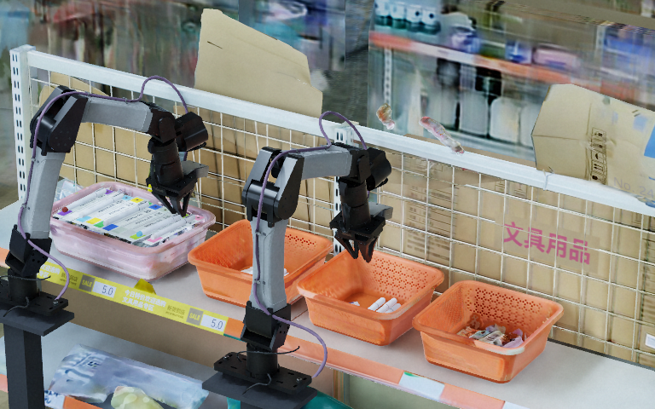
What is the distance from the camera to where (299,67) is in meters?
4.454

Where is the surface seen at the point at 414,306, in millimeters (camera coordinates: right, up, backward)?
(182, -214, -4326)

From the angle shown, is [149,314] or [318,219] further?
[149,314]

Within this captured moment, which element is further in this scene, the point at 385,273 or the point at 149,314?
the point at 149,314

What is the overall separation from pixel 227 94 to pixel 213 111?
61 millimetres

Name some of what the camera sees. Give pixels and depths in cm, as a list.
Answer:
- tall cardboard sheet (241, 55): 453.8 cm
- translucent wrapper (455, 147): 428.7 cm
- orange basket (489, 309): 434.2 cm
- long flat packet (124, 200): 475.3 cm
- translucent plastic bag (98, 379): 471.9 cm

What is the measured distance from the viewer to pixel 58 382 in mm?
4757

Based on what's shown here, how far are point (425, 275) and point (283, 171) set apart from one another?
584mm

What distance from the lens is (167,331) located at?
491.9 centimetres

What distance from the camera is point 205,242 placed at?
14.853 feet

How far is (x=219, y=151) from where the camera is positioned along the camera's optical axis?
467.9 cm

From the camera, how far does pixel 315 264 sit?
4493mm

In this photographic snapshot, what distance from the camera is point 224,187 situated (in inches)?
186.00

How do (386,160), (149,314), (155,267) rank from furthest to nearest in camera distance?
(149,314) → (155,267) → (386,160)

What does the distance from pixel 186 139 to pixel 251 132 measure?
6.66 inches

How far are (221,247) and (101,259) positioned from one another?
276mm

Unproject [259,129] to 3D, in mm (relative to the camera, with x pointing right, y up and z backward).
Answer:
(-151, 168, -4578)

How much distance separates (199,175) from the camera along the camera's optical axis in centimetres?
459.0
